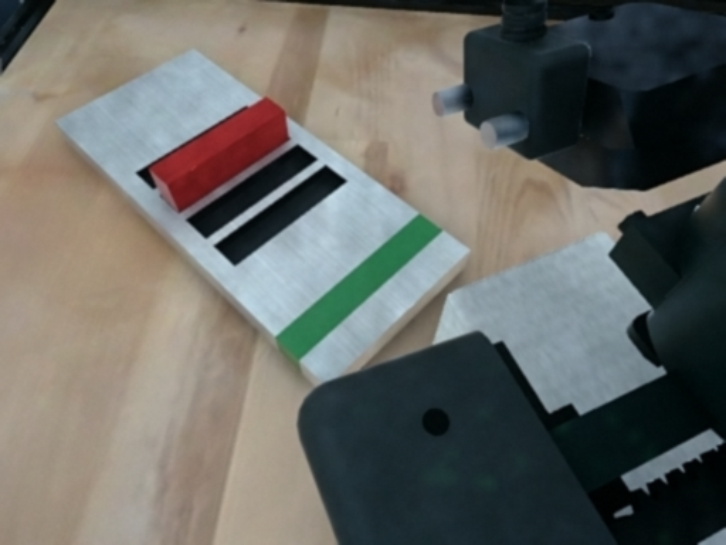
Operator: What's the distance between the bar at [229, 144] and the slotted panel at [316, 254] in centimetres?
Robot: 6.4cm
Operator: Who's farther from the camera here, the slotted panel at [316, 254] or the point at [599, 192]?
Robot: the point at [599, 192]
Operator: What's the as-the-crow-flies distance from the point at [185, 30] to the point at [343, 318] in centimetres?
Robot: 23.7cm
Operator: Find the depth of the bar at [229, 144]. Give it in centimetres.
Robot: 22.7cm
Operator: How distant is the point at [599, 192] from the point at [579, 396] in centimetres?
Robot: 14.9cm
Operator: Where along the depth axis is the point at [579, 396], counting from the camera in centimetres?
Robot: 14.4cm
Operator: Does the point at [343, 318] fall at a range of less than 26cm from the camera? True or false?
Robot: true
